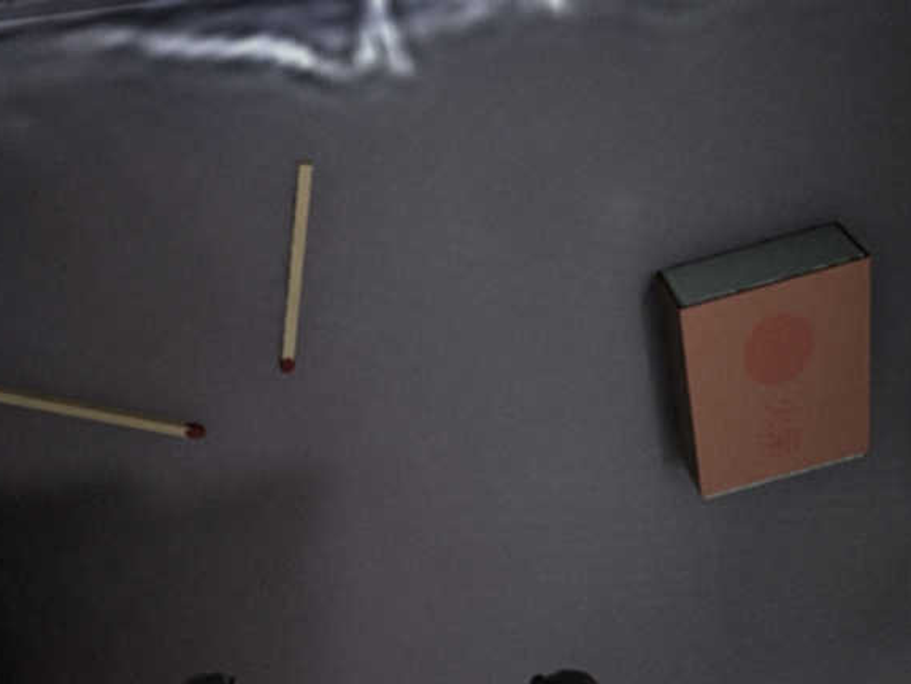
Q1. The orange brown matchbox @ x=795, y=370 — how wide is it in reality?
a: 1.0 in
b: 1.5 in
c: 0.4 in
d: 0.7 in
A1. b

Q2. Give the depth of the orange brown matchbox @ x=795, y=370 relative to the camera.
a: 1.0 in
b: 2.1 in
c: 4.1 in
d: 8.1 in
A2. d

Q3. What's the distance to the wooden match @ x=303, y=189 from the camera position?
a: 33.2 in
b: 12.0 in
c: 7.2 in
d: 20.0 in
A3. c

